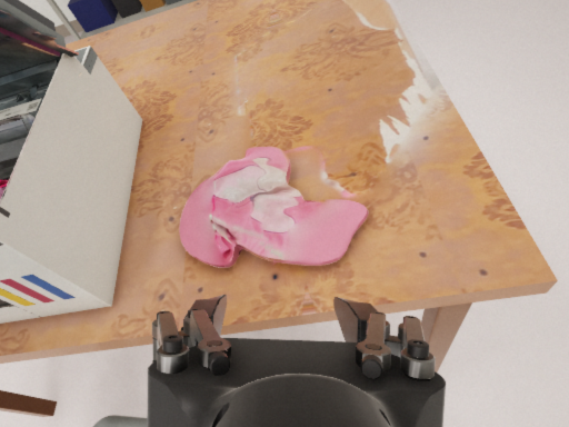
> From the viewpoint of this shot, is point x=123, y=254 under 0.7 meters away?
Yes.
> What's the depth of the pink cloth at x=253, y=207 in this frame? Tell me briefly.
The depth is 0.464 meters.
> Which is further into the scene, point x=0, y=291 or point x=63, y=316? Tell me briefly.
That would be point x=63, y=316.
